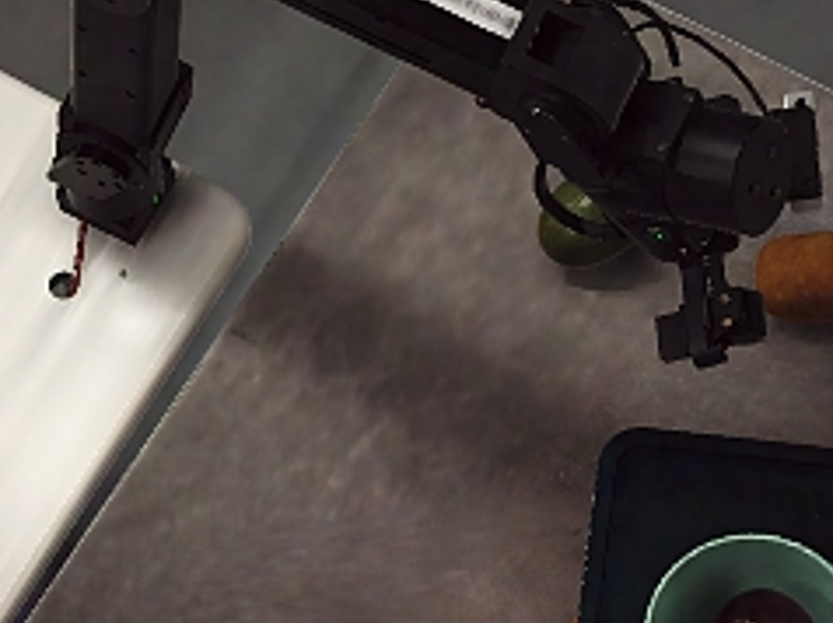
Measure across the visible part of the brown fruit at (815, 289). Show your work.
True size ≈ 5.4 cm
Edges: (815, 231), (815, 322)
Size in the image = 322 - 231 = 91 px
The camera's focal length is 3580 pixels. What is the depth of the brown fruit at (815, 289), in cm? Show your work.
Distance from the camera = focal length * true size / size in the image = 3580 * 5.4 / 91 = 212.4 cm
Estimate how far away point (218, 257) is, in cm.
222.3
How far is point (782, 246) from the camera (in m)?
2.164
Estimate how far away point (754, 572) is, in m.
2.026
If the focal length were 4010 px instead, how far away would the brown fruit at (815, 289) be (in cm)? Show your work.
Distance from the camera = focal length * true size / size in the image = 4010 * 5.4 / 91 = 238.0 cm
